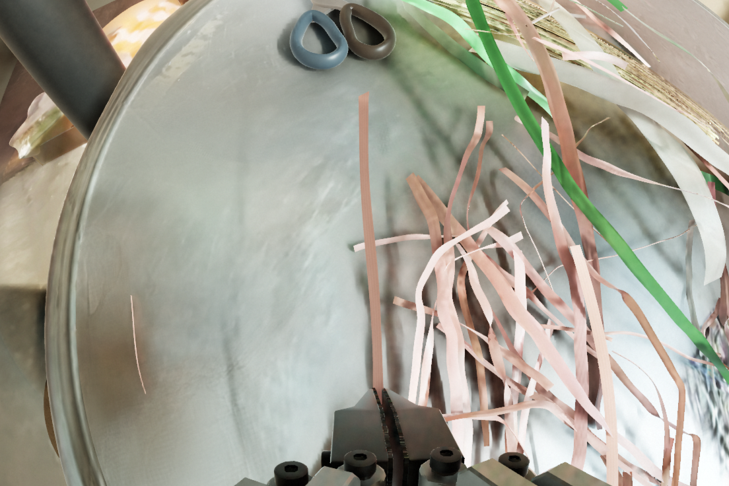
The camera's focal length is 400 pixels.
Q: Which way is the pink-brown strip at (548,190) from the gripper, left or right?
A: Right.
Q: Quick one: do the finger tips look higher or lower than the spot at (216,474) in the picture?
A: Higher.
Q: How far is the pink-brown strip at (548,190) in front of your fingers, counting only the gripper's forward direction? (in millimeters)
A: 60 mm.
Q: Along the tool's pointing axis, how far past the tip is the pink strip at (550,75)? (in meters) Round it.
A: 0.07 m.
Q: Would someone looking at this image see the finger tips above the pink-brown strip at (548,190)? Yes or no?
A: No.
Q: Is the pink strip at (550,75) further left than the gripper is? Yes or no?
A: No.
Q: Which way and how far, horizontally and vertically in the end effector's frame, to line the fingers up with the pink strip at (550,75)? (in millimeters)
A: Right by 110 mm / up by 157 mm.
